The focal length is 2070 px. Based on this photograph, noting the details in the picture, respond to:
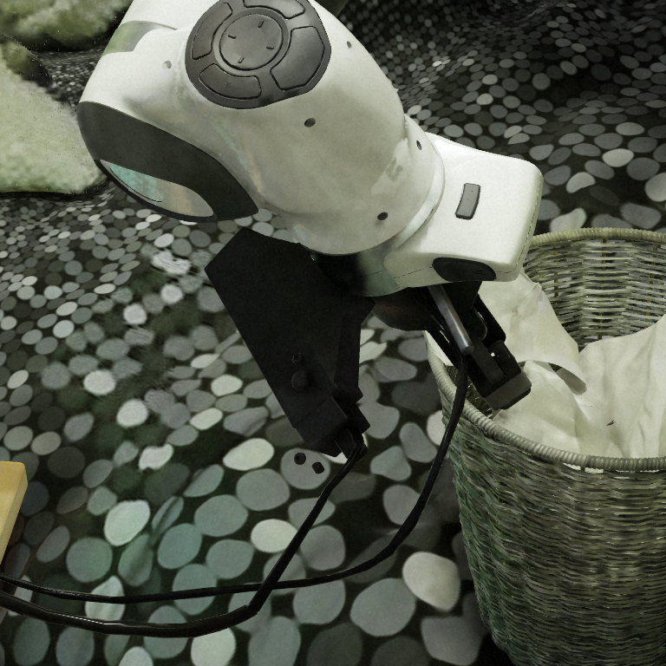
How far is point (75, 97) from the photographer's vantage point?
89.14 inches

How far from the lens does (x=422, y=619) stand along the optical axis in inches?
63.87

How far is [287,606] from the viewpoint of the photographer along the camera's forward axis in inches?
65.69

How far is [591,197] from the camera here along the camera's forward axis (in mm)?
2059

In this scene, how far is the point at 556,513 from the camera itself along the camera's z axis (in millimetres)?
1431

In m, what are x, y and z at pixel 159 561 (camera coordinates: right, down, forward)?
(-0.144, 0.190, 1.726)

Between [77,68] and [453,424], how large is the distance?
4.367 ft

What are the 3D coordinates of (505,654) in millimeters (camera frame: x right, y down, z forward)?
(134, 249, 1607)

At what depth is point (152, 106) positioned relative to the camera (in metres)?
1.030

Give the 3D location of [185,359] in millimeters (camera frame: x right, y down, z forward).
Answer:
(-139, 25, 1945)

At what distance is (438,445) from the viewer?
5.946ft

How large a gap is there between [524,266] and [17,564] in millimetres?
543

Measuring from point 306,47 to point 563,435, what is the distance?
1.954ft

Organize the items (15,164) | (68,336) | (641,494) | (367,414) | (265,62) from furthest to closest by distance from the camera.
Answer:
(15,164)
(68,336)
(367,414)
(641,494)
(265,62)

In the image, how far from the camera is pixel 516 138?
218.9cm

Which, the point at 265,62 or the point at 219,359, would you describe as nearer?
the point at 265,62

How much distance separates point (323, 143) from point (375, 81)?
4.5 centimetres

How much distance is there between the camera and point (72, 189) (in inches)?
83.78

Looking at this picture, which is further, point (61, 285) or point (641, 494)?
point (61, 285)

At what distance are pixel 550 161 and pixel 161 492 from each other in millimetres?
609

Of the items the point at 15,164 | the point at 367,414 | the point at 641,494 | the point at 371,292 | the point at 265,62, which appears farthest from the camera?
the point at 15,164

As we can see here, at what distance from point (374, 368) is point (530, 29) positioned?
63.9 centimetres

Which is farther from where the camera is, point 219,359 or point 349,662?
point 219,359
